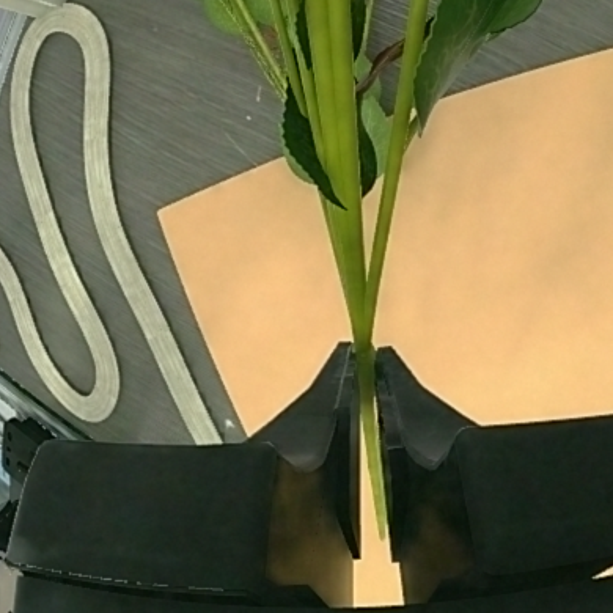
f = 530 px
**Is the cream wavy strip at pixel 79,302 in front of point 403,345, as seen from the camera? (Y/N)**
N

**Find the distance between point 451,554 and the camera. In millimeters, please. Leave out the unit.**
42

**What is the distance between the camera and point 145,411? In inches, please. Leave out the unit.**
16.8

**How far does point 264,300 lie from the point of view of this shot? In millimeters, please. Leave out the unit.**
366

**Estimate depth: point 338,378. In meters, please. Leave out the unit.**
0.115

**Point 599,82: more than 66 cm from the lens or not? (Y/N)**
N

